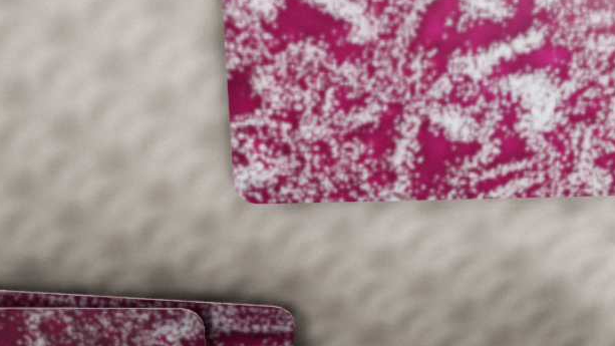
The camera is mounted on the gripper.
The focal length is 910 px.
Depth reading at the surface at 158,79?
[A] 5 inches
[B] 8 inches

[A] 5 inches

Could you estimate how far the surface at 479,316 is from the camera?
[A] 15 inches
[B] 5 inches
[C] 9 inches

[B] 5 inches

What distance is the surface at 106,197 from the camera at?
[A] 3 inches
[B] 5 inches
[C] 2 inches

[B] 5 inches

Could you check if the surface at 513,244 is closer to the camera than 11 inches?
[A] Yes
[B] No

[A] Yes

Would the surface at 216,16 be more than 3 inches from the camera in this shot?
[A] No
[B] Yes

[B] Yes

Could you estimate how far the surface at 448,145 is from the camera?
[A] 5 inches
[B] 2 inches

[A] 5 inches

